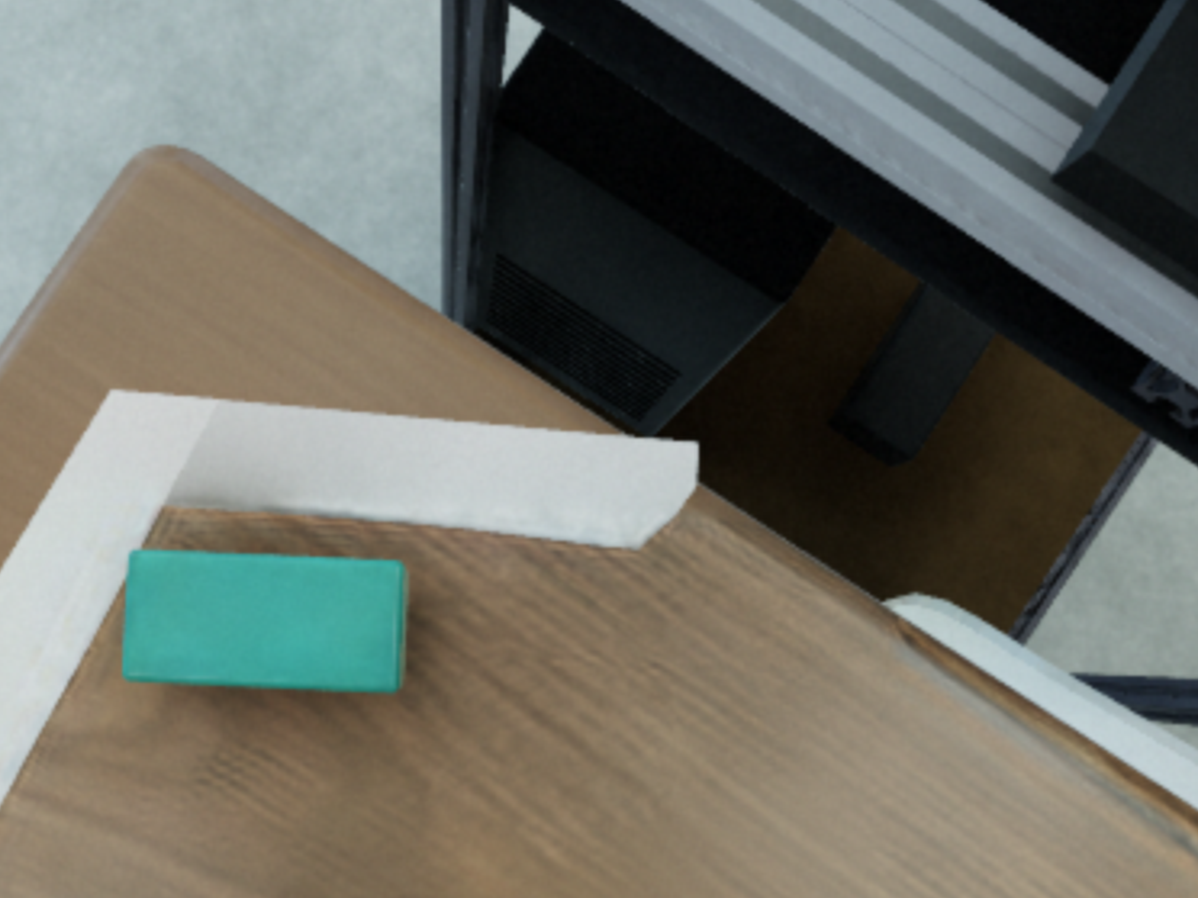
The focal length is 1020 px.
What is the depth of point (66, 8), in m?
0.938
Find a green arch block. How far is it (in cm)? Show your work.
Location: (272, 603)
Edges: (125, 615), (405, 627)
Apparent size = √((405 - 125)² + (627 - 615)²) = 280 px
Physical size ≈ 6.0 cm
Depth = focal length · physical size / apparent size = 1020 · 6.0 / 280 = 21.9 cm
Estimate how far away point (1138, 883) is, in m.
0.249
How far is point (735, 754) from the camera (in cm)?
24.9
